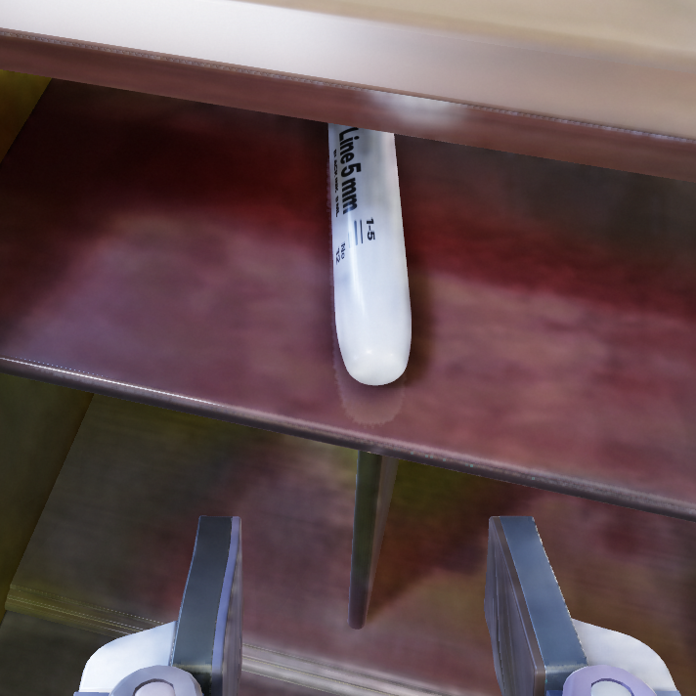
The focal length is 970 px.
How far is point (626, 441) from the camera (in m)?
0.22
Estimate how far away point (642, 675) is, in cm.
13.1
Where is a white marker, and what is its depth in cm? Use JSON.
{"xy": [380, 253], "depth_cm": 22.8}
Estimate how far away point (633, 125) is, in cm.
11.9
